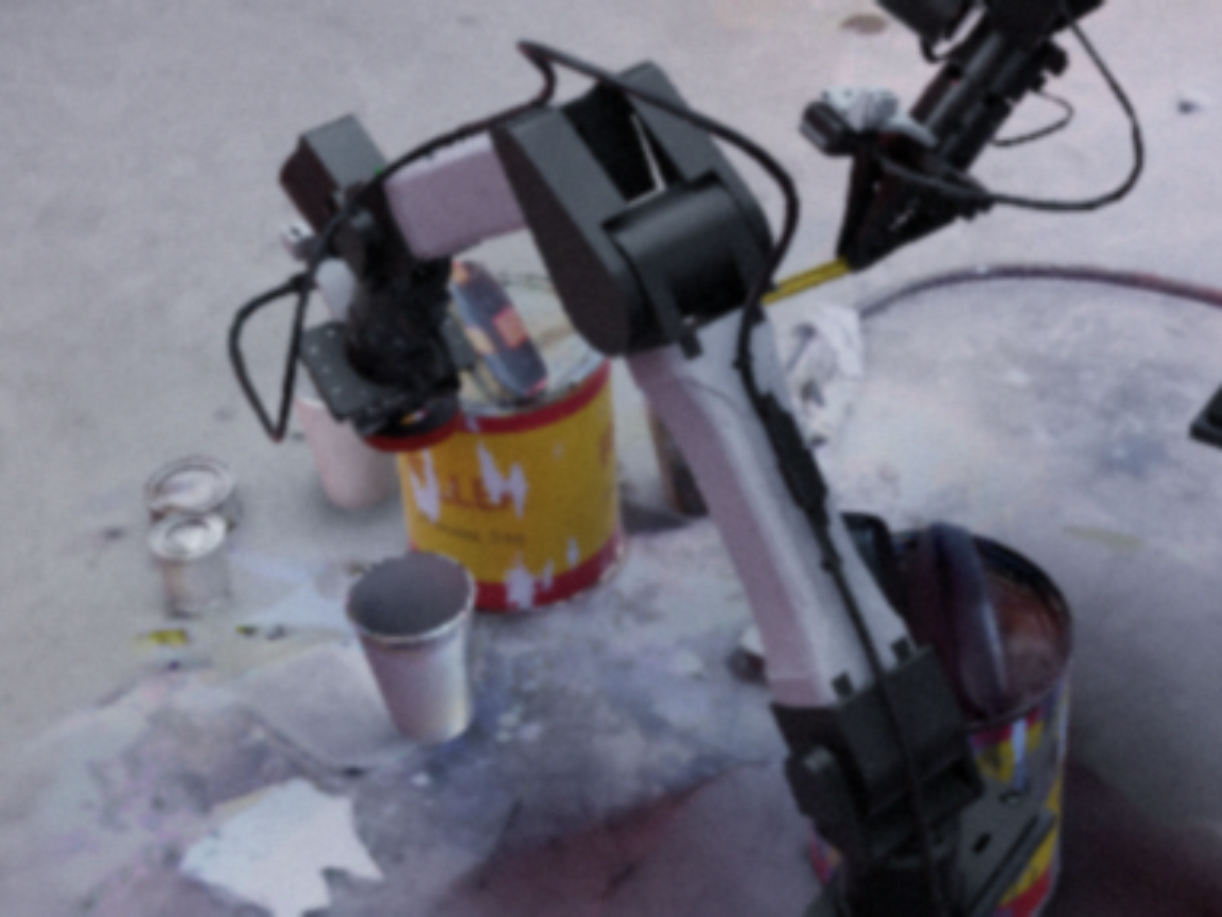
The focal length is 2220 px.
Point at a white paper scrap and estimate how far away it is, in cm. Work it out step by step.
Location: (291, 864)
Edge pixels: (200, 881), (351, 828)
Size in pixels = √((351 − 200)² + (881 − 828)²) = 160 px
Physical size ≈ 10.6 cm
Distance from the camera = focal length × physical size ÷ size in pixels = 2220 × 10.6 ÷ 160 = 147.1 cm
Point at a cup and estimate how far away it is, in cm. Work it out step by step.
Location: (434, 647)
Edge pixels: (406, 738), (411, 551)
Size in pixels = √((411 − 406)² + (738 − 551)²) = 187 px
Physical size ≈ 13.4 cm
Distance from the camera = focal length × physical size ÷ size in pixels = 2220 × 13.4 ÷ 187 = 159.1 cm
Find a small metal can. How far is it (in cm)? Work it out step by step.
Location: (205, 558)
Edge pixels: (182, 512), (206, 610)
Size in pixels = √((206 − 182)² + (610 − 512)²) = 101 px
Physical size ≈ 7.7 cm
Distance from the camera = focal length × physical size ÷ size in pixels = 2220 × 7.7 ÷ 101 = 169.2 cm
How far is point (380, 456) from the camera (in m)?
1.746
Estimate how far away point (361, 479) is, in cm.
175.2
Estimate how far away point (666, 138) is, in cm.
107.9
